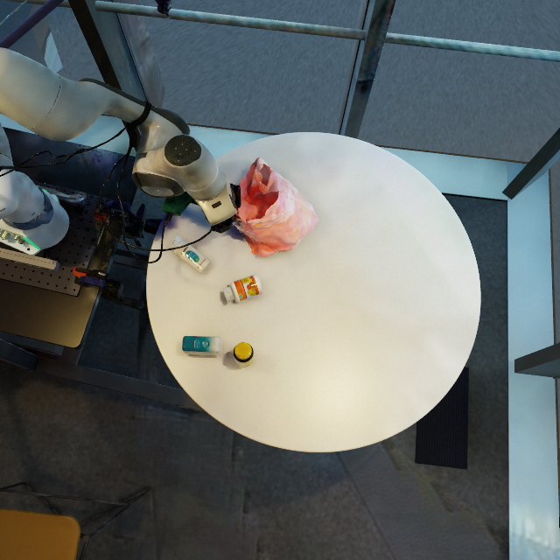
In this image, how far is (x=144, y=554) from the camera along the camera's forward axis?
2.243 meters

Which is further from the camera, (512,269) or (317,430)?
(512,269)

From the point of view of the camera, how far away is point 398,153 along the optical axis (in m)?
2.800

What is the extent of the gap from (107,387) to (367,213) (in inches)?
54.86

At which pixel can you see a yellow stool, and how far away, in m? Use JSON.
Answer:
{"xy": [34, 536], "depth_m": 1.595}

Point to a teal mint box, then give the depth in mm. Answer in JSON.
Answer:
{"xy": [214, 348], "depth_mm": 1362}

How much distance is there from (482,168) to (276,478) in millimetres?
1805

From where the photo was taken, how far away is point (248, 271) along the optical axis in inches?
58.72

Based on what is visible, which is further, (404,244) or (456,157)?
(456,157)

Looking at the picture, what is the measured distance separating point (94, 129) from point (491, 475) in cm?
249.7

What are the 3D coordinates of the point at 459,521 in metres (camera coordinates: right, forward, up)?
(0.751, 2.299, -1.011)

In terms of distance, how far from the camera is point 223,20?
1.912 m

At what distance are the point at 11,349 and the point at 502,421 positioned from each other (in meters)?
2.056

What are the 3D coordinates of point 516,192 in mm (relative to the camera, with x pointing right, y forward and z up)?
(1145, 2662, 425)

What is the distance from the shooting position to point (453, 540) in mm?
2278

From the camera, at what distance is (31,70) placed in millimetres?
905

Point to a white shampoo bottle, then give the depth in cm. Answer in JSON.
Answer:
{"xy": [185, 253], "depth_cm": 146.9}

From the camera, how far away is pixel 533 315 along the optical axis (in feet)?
8.393

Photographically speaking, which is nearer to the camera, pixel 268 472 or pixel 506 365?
pixel 268 472

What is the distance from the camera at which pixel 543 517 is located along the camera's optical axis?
2.299 metres
